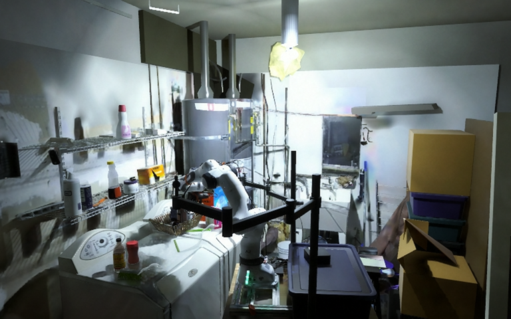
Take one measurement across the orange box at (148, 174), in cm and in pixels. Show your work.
Real size ≈ 20.2 cm
Edge pixels: (138, 177), (164, 172)
Size in the image = sqrt((164 - 138)^2 + (177 - 172)^2) = 26 px
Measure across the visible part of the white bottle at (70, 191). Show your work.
Real size ≈ 26.6 cm
Edge pixels: (69, 168), (73, 216)
Size in the image = sqrt((73 - 69)^2 + (216 - 168)^2) = 48 px
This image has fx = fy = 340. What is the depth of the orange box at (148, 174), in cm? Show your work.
Distance = focal length * real size / size in the image = 340 * 20.2 / 26 = 264.2 cm
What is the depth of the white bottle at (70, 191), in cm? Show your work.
Distance = focal length * real size / size in the image = 340 * 26.6 / 48 = 188.4 cm
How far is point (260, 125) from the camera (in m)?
4.151
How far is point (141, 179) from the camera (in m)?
2.598
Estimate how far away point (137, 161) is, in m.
2.872
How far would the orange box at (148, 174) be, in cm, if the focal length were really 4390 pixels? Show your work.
Distance = focal length * real size / size in the image = 4390 * 20.2 / 26 = 3410.7 cm
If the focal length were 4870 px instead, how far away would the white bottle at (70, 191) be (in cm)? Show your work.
Distance = focal length * real size / size in the image = 4870 * 26.6 / 48 = 2698.8 cm
